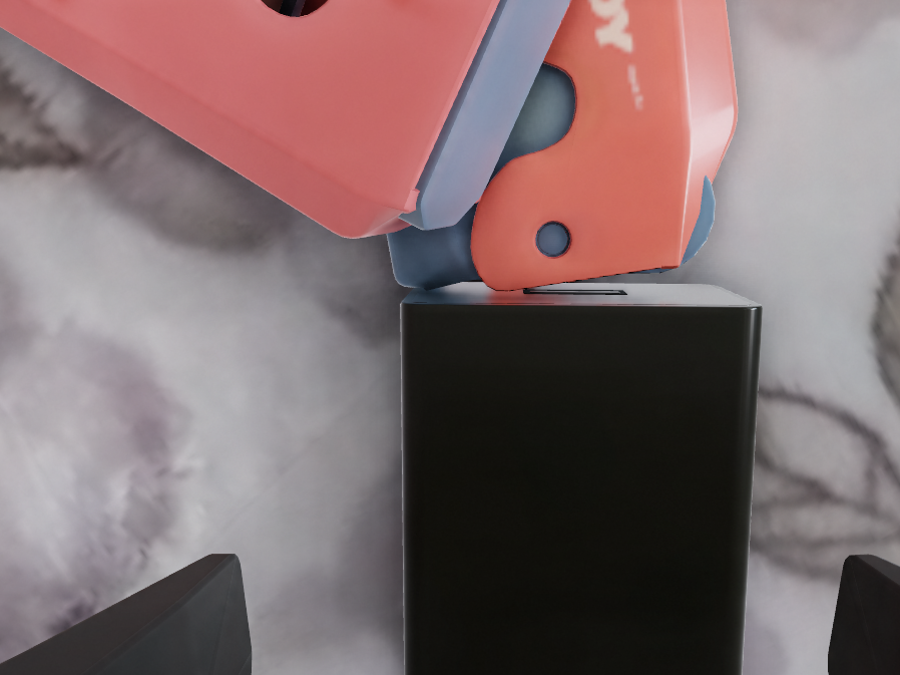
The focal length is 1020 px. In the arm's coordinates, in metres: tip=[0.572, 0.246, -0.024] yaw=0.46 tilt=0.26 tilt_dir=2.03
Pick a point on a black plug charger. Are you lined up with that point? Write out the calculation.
Black plug charger: pixel (583, 562)
Spot straight below the gripper: (535, 554)
Offset right in the image ≈ 0.006 m
Offset up in the image ≈ -0.001 m
Image right, in the arm's axes = (cos(yaw), sin(yaw)) = (cos(0.46), sin(0.46)) = (0.896, 0.444)
Image up, in the arm's axes = (-sin(yaw), cos(yaw)) = (-0.444, 0.896)
Move = offset right × image right + offset up × image up = 0.006 × (0.896, 0.444) + (-0.001) × (-0.444, 0.896) = (0.006, 0.002) m
New position = tip + move = (0.572, 0.246) + (0.006, 0.002) = (0.578, 0.248) m
Length of the move = √(0.006² + 0.002²) = 0.006 m
Lined up (within 0.02 m)? 0.006 < 0.02, so yes
